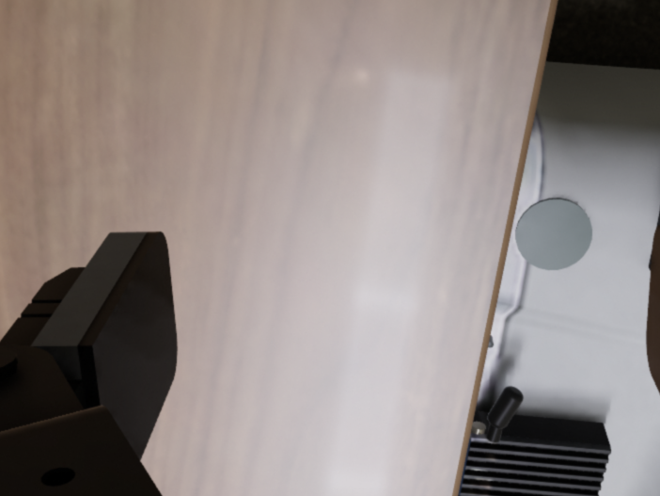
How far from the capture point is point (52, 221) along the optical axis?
34.1 centimetres

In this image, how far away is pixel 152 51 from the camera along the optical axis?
0.319 meters

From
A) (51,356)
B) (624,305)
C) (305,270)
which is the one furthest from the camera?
(624,305)

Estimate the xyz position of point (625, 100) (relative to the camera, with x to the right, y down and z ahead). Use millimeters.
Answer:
(254, -127, 948)

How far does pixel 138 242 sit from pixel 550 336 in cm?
81.7

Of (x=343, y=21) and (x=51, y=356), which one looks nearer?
(x=51, y=356)

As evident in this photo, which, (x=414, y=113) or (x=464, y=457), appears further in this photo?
(x=464, y=457)

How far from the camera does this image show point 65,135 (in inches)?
13.01

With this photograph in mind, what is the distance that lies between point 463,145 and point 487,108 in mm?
13

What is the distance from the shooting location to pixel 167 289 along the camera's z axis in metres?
0.154

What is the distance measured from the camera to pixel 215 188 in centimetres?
33.4

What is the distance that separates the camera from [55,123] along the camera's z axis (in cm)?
32.9

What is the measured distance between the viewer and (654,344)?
0.150 metres

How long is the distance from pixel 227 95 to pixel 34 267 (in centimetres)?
8.3

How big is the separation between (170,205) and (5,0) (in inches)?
2.90

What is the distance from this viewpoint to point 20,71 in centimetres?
32.4

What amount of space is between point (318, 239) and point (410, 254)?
1.12 inches

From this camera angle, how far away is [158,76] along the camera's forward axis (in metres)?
0.322

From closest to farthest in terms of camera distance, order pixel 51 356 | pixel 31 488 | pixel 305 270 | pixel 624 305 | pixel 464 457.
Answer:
pixel 31 488, pixel 51 356, pixel 305 270, pixel 464 457, pixel 624 305

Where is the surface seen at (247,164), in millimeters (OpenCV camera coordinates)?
(-24, -25, 330)

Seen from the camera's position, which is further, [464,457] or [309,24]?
[464,457]

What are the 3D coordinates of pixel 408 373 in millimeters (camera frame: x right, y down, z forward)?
(25, 40, 354)

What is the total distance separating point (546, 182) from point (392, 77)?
0.555m
